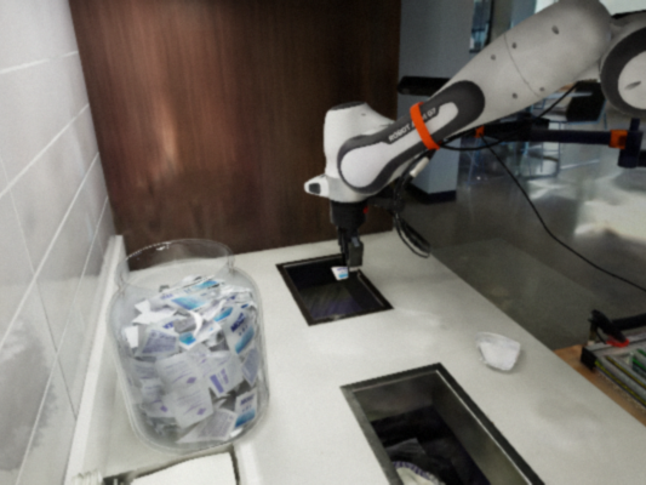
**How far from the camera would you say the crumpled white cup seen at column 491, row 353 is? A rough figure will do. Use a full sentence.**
The range from the camera to the crumpled white cup seen at column 491, row 353 is 84 cm.

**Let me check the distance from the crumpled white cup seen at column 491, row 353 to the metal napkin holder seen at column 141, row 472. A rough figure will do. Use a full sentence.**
The direct distance between the crumpled white cup seen at column 491, row 353 and the metal napkin holder seen at column 141, row 472 works out to 59 cm.

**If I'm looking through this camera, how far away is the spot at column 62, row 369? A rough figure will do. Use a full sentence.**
The spot at column 62, row 369 sits 56 cm from the camera.

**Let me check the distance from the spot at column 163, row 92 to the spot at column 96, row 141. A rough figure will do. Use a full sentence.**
The spot at column 163, row 92 and the spot at column 96, row 141 sit about 18 cm from each other.

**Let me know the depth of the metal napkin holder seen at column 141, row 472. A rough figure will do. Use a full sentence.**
The range from the camera to the metal napkin holder seen at column 141, row 472 is 51 cm.

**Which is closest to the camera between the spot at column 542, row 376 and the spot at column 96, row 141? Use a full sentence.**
The nearer to the camera, of the spot at column 542, row 376 and the spot at column 96, row 141, is the spot at column 542, row 376.

